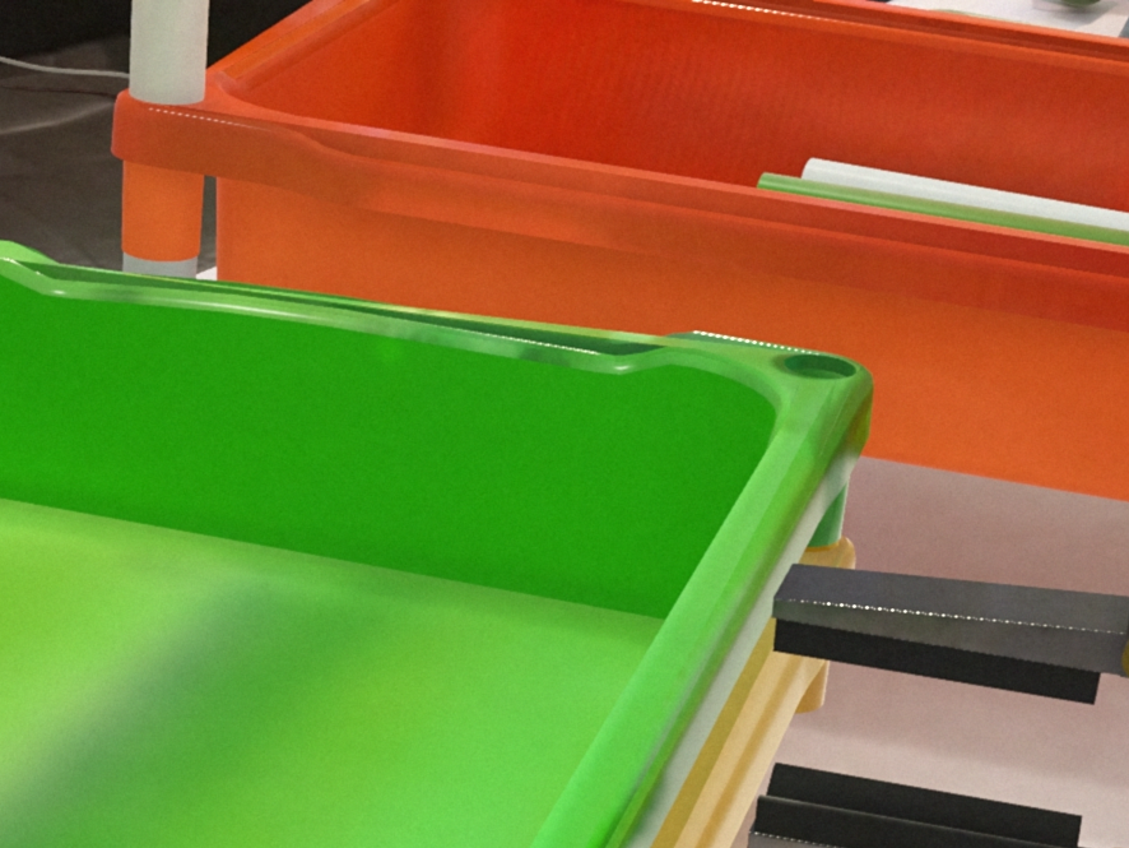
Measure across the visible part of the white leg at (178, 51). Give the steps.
Real size ~ 2.2 cm
Opposite edges: (131, 50), (206, 53)
Apparent size = sqrt((206 - 131)**2 + (53 - 50)**2) = 75 px
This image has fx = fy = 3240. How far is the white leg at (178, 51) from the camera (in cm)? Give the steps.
Depth = focal length * real size / apparent size = 3240 * 2.2 / 75 = 95.0 cm
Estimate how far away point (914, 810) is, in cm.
69.0
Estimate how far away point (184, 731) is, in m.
0.80
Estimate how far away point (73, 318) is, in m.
0.91
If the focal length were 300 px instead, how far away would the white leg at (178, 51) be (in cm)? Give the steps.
Depth = focal length * real size / apparent size = 300 * 2.2 / 75 = 8.8 cm
